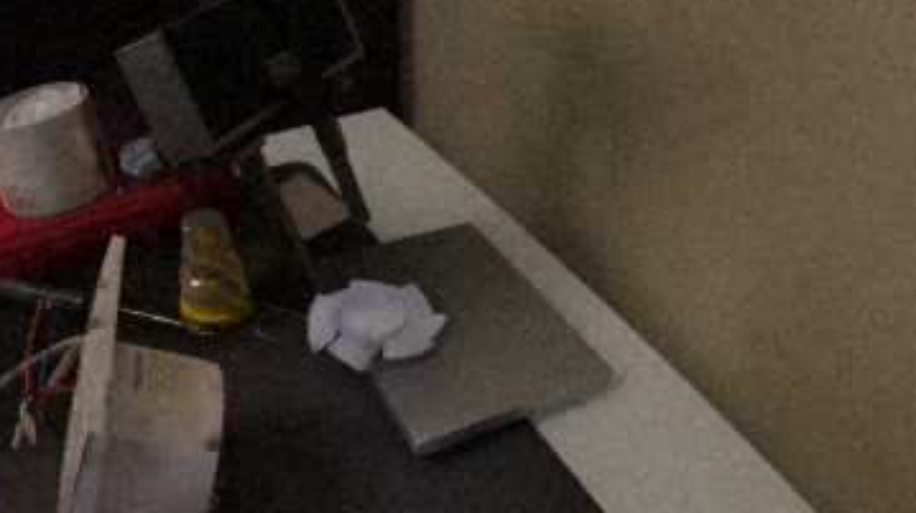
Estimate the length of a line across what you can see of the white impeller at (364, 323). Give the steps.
Real size ~ 9.1 cm
Edge pixels: (308, 341), (428, 304)
Size in pixels = sqrt((428 - 308)**2 + (341 - 304)**2) = 126 px
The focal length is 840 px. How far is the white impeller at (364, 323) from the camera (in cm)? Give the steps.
Distance from the camera = focal length * real size / size in pixels = 840 * 9.1 / 126 = 60.7 cm
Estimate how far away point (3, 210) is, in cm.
68.5
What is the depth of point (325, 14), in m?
0.526
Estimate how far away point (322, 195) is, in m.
0.742
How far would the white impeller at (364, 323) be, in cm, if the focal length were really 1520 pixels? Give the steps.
Distance from the camera = focal length * real size / size in pixels = 1520 * 9.1 / 126 = 109.8 cm
